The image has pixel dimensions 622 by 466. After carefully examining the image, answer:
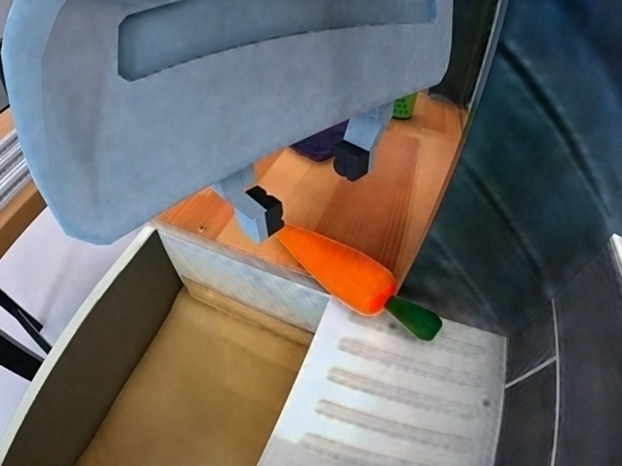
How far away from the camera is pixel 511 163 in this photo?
89 millimetres

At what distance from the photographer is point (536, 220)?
0.10 m

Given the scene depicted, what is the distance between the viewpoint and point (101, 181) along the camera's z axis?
0.06 metres

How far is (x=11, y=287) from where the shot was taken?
27.52 inches

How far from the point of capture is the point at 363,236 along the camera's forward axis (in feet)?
0.68

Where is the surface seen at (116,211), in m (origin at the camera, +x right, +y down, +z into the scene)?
(-0.049, -0.005, 0.067)

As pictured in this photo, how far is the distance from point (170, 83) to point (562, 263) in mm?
162

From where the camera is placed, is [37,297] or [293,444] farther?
[37,297]

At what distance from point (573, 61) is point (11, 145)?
0.57m

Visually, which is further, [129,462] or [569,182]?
[129,462]

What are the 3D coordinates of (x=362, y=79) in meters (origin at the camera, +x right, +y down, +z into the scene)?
(0.020, -0.060, 0.108)

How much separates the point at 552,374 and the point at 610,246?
6.3 centimetres

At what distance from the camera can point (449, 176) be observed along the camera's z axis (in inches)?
4.29

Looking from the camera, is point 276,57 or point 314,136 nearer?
point 276,57

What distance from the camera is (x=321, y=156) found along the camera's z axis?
0.840 feet

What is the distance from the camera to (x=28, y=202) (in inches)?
8.75

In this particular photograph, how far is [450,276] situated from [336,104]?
99 millimetres
